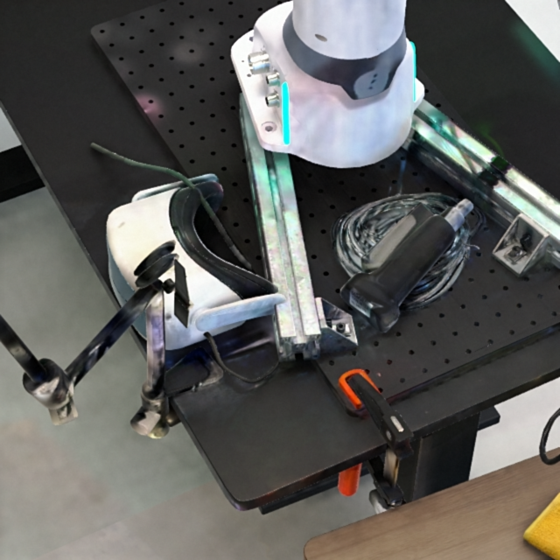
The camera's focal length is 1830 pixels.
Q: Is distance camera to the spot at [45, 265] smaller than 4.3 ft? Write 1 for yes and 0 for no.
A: 0
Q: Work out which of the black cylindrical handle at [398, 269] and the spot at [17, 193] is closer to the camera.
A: The nearer to the camera, of the black cylindrical handle at [398, 269] and the spot at [17, 193], is the black cylindrical handle at [398, 269].
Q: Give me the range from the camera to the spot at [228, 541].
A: The spot at [228, 541] sits 8.4 ft from the camera.
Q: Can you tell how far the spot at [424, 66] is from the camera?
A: Judging by eye, the spot at [424, 66] is 6.7 ft from the camera.
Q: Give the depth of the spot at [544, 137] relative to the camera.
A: The z-distance from the camera to the spot at [544, 137] is 6.5 ft.
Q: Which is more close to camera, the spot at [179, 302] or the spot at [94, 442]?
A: Comparing the spot at [179, 302] with the spot at [94, 442], the nearer to the camera is the spot at [179, 302].
